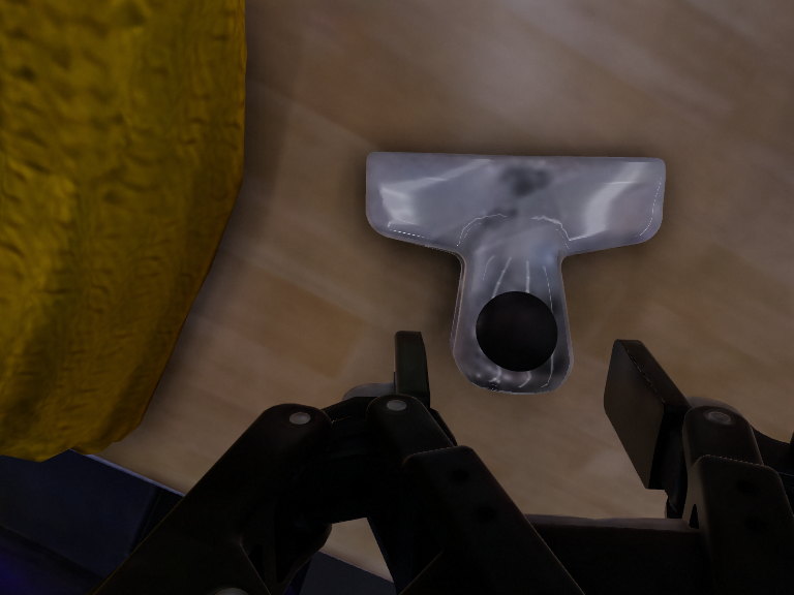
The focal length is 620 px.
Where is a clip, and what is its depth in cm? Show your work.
Pixel: (506, 196)
Edge pixels: (511, 394), (516, 156)
Apparent size = √((516 - 511)² + (394 - 156)²) = 238 px
Physical size ≈ 6.9 cm
Distance = focal length · physical size / apparent size = 620 · 6.9 / 238 = 18.0 cm
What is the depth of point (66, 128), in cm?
14.5
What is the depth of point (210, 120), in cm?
15.9
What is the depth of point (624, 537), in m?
0.09
